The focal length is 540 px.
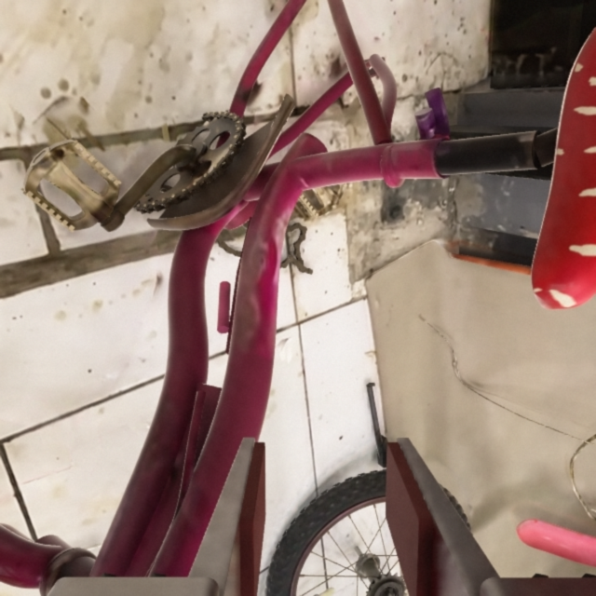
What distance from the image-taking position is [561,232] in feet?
0.996

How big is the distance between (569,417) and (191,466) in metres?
0.816

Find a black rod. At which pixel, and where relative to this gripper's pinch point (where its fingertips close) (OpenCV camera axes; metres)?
(381, 453), offset (0.140, 0.223, 0.797)

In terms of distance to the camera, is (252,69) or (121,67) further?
(252,69)

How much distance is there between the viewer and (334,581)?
996mm

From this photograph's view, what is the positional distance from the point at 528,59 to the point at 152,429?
78.6cm

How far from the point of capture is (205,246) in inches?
21.07

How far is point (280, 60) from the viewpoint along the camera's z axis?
65.9 cm

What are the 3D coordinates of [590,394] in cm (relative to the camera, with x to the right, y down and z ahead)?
(49.7, 16.4, 91.1)

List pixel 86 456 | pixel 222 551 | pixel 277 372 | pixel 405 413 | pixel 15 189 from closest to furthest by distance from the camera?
pixel 222 551 → pixel 15 189 → pixel 86 456 → pixel 277 372 → pixel 405 413

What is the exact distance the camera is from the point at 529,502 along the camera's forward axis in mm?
1061

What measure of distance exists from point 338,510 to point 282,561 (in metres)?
0.118

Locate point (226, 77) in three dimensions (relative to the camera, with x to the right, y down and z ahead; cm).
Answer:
(-8.3, -25.6, 62.4)

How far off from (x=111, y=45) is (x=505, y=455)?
96.3 centimetres

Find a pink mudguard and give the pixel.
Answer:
(567, 541)

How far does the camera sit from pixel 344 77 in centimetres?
68.9

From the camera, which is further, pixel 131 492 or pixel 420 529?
pixel 131 492

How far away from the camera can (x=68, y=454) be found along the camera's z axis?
63.0 centimetres

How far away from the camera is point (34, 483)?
0.616 metres
